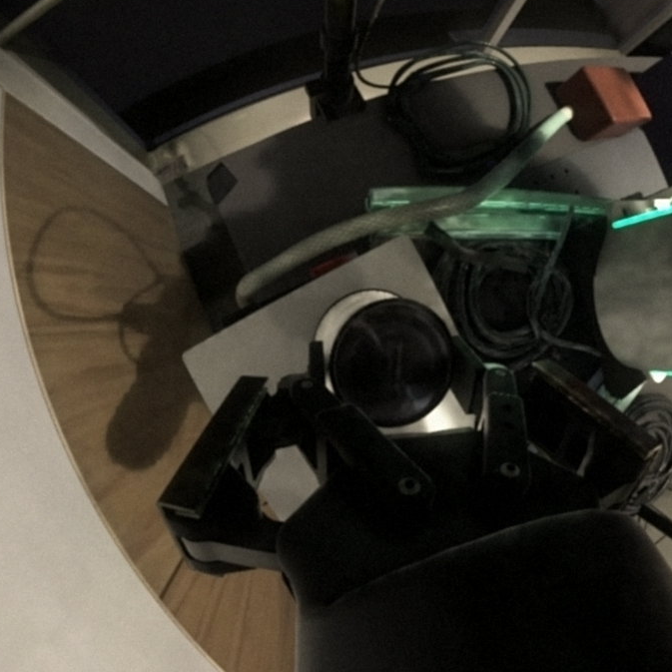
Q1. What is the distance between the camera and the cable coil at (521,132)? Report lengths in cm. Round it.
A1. 29 centimetres

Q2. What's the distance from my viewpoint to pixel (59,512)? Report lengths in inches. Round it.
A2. 12 inches

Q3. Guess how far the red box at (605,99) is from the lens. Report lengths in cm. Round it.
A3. 24 centimetres

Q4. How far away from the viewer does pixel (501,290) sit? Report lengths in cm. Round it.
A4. 31 centimetres

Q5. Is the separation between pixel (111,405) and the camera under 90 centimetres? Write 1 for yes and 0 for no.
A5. 1

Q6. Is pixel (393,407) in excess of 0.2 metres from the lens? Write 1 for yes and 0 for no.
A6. 0

